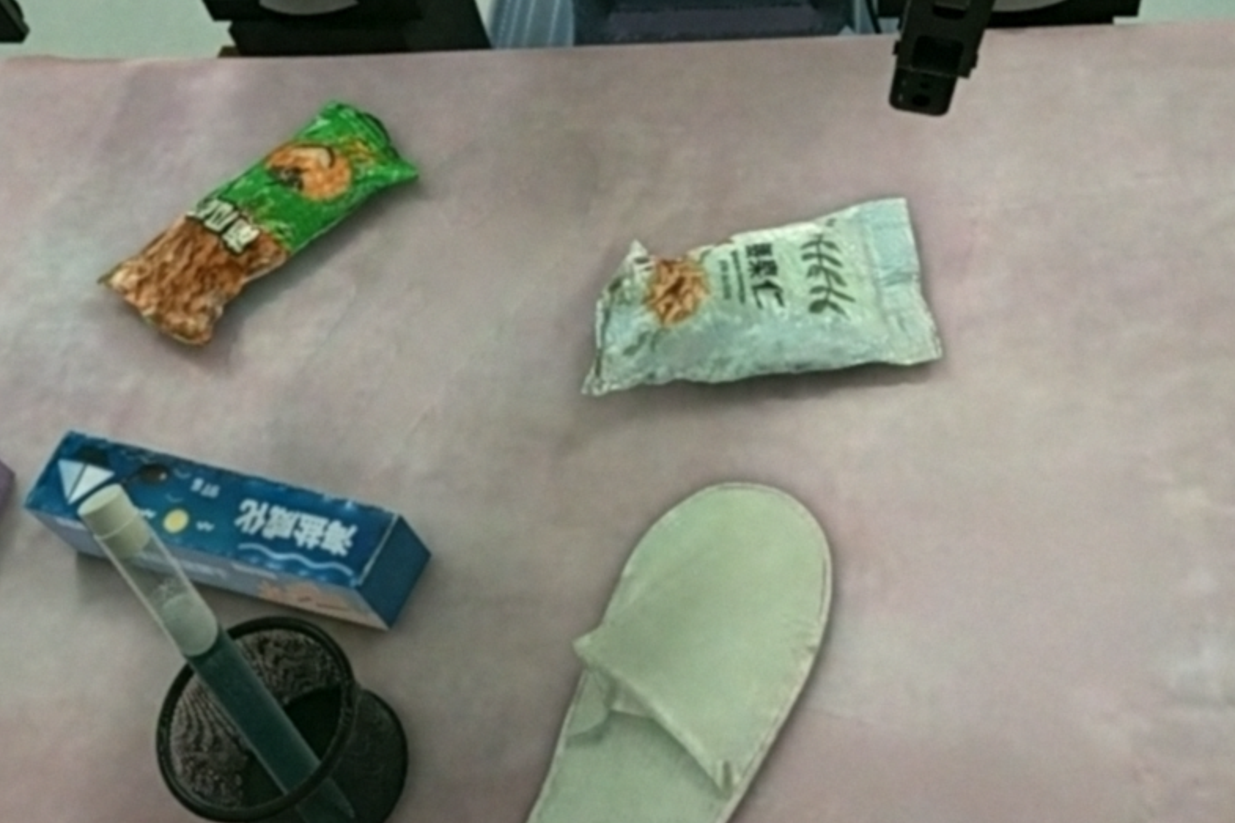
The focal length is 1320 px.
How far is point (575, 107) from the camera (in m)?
0.899
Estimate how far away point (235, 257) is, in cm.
82.7
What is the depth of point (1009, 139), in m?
0.829
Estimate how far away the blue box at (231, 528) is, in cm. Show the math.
Real size: about 21.5 cm
Edge pixels: (37, 479), (419, 577)
Size in the image = sqrt((419 - 37)^2 + (577 - 479)^2) = 394 px
Depth = focal length * real size / size in the image = 1320 * 21.5 / 394 = 72.0 cm
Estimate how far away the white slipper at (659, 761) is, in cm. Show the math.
Real size: about 9.3 cm
Edge pixels: (568, 714), (737, 802)
Size in the image = sqrt((737 - 568)^2 + (802 - 714)^2) = 191 px
Depth = focal length * real size / size in the image = 1320 * 9.3 / 191 = 64.3 cm
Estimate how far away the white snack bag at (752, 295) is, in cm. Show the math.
Real size: about 18.9 cm
Edge pixels: (594, 312), (920, 278)
Size in the image = sqrt((920 - 594)^2 + (312 - 278)^2) = 328 px
Depth = focal length * real size / size in the image = 1320 * 18.9 / 328 = 76.1 cm
